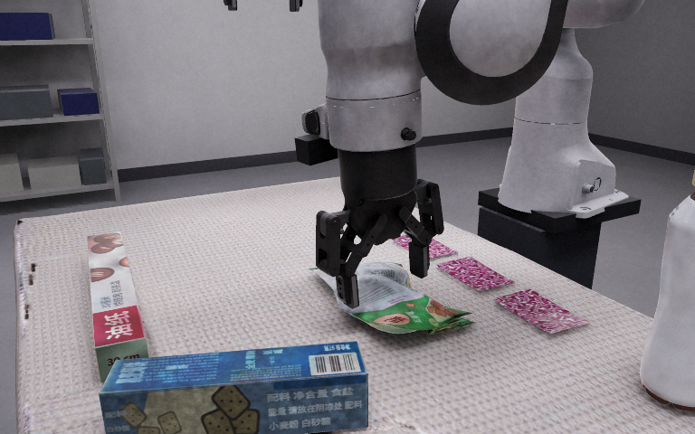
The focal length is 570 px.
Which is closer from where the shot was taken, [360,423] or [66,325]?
[360,423]

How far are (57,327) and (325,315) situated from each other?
0.28 m

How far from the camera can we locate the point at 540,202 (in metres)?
0.90

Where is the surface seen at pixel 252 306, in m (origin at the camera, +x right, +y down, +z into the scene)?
(-0.107, 0.101, 0.645)

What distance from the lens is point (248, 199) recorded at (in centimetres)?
104.0

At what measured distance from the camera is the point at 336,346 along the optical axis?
0.47 meters

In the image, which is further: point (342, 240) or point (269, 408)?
point (342, 240)

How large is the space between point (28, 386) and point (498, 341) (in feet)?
1.44

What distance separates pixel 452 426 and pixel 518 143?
0.57 meters

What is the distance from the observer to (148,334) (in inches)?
23.21

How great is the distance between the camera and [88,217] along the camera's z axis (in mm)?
945

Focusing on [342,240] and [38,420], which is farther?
[342,240]

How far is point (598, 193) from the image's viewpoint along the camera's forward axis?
941 millimetres

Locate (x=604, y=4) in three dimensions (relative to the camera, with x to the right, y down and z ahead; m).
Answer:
(0.338, -0.280, 0.754)

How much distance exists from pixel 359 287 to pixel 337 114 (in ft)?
0.67

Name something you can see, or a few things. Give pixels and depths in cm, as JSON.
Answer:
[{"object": "pink patterned rectangle", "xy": [550, 323], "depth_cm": 60.2}, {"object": "pink patterned card", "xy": [462, 271], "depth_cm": 72.9}]

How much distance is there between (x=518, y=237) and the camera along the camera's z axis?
3.030 ft

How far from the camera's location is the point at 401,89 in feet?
1.62
